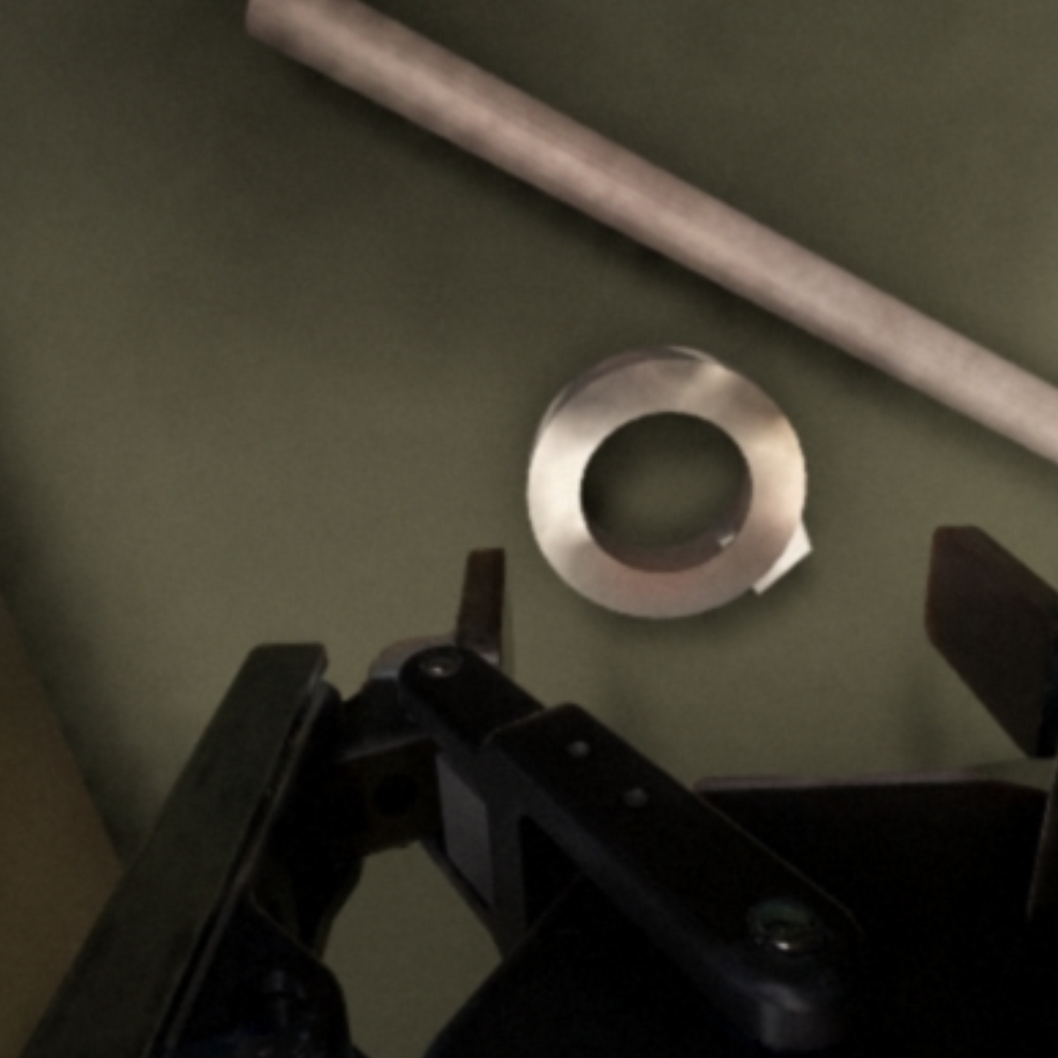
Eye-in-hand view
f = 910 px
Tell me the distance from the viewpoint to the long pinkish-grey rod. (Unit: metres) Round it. About 0.20 m
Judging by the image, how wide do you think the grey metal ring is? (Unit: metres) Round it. About 0.06 m
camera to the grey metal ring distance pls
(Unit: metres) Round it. About 0.22 m
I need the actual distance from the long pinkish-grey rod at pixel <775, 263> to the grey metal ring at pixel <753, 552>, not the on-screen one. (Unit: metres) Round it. About 0.07 m
